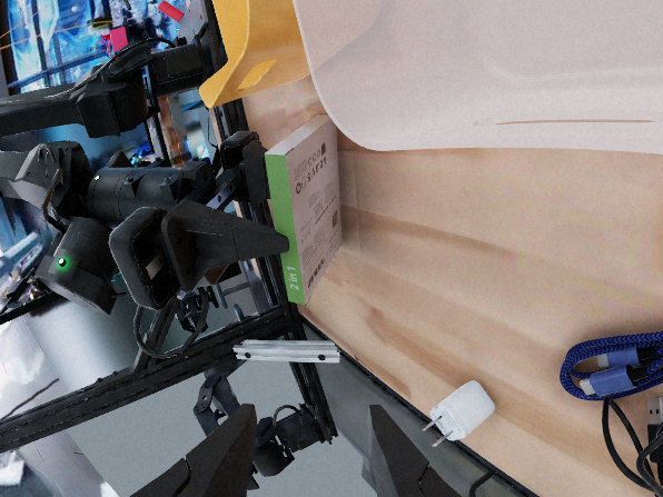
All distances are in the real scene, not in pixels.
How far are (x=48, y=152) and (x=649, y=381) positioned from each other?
0.44 metres

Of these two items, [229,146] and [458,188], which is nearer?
[458,188]

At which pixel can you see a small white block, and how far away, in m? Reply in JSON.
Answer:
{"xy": [463, 407], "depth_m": 0.208}

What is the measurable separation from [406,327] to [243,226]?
146 mm

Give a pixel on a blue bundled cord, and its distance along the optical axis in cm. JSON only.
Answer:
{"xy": [625, 380], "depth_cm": 11.2}

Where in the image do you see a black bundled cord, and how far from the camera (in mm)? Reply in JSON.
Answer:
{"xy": [659, 429], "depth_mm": 92}

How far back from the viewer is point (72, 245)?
0.24 m

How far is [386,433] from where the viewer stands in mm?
94

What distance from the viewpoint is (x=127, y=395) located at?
16.17 inches

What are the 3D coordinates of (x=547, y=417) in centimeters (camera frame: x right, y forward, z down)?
(12.5, 17.3, 9.8)

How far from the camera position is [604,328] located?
129 mm

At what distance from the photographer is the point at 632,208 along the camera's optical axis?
0.10m

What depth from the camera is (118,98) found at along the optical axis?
0.33 m

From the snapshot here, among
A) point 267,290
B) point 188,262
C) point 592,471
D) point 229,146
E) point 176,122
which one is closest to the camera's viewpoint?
point 592,471

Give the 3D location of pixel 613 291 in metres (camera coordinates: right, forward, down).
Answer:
(0.116, 0.121, 0.018)

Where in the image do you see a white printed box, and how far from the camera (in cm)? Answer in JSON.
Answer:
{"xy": [303, 161], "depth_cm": 21.7}

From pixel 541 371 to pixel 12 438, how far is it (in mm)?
607

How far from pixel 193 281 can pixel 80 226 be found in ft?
0.39

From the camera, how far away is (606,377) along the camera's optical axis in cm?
12.0

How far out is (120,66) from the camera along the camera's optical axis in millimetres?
319

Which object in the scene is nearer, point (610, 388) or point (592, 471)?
point (610, 388)
